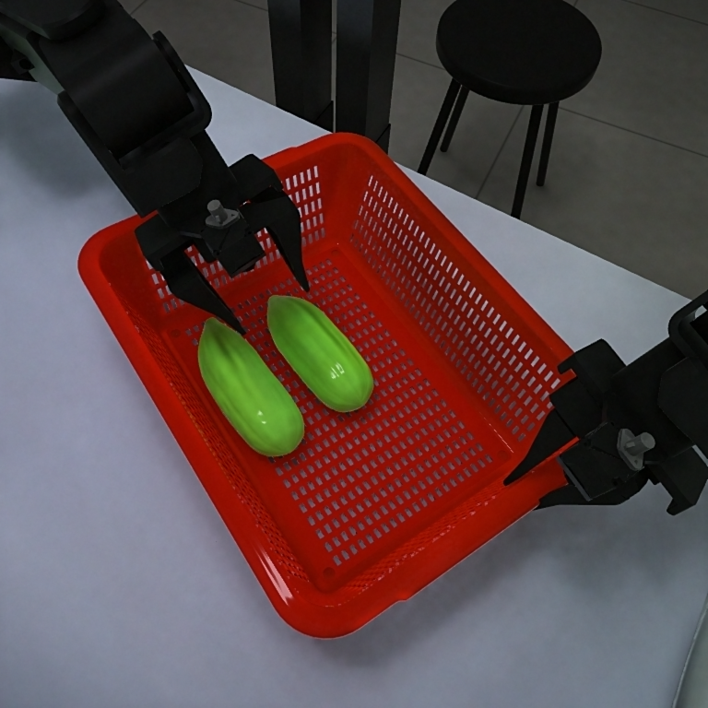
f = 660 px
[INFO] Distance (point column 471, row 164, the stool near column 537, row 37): 19.0 inches
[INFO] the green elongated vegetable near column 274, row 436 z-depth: 19.3 inches
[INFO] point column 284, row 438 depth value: 19.4 inches
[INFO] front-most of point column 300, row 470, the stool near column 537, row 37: Point column 300, row 470
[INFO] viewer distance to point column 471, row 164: 68.2 inches
